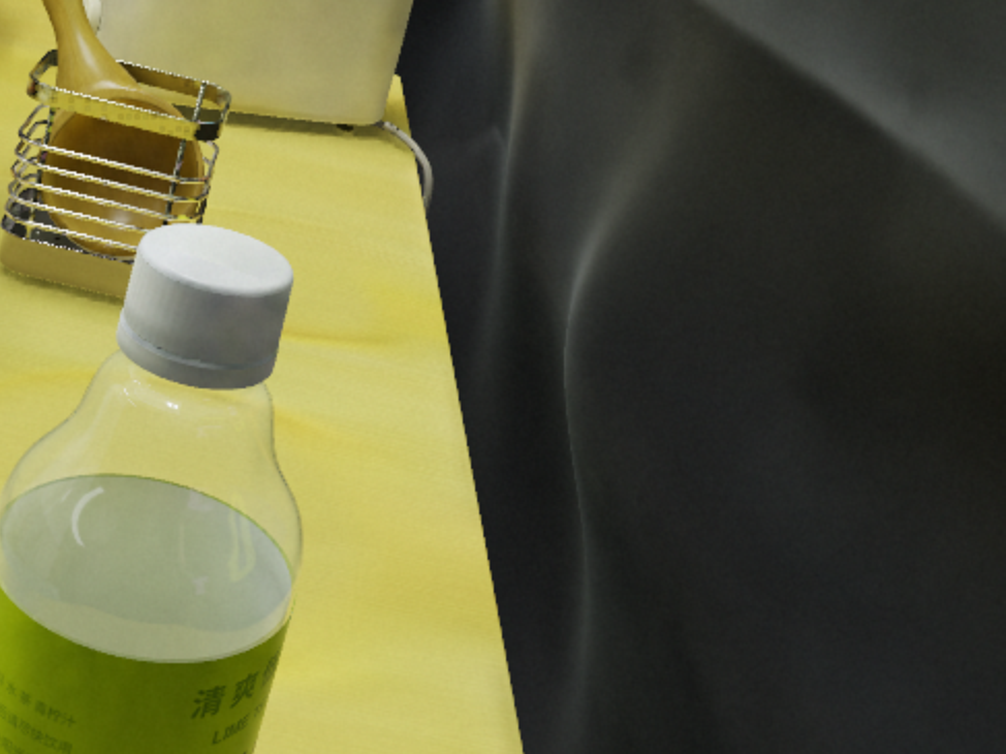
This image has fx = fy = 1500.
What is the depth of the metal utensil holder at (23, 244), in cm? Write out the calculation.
Physical size ≈ 9.8 cm
Edge pixels: (14, 153), (206, 199)
Size in pixels = sqrt((206 - 14)^2 + (199 - 153)^2) = 197 px
Distance from the camera = focal length * physical size / size in pixels = 1500 * 9.8 / 197 = 74.6 cm
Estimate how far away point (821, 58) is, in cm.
79.2
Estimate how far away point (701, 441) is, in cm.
77.7
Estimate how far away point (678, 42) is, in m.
0.977
